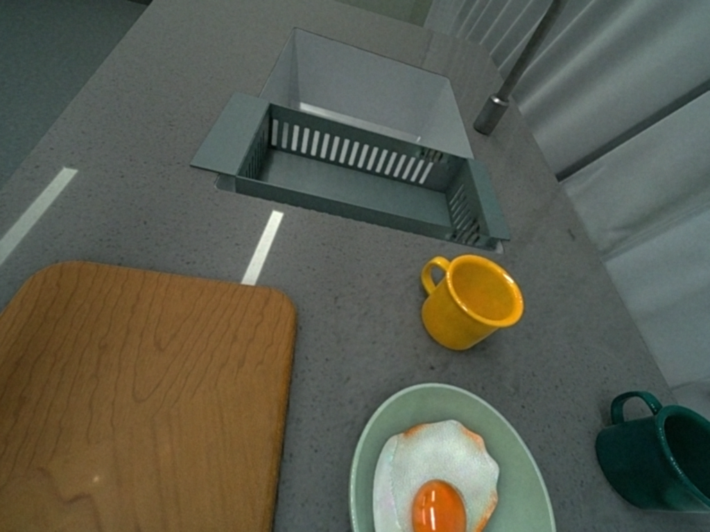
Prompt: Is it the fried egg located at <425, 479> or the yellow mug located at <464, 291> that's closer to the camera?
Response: fried egg

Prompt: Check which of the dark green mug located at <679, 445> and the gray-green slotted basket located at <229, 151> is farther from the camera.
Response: gray-green slotted basket

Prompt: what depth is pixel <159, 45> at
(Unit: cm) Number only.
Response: 54.1

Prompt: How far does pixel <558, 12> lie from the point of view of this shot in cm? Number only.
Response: 51.0

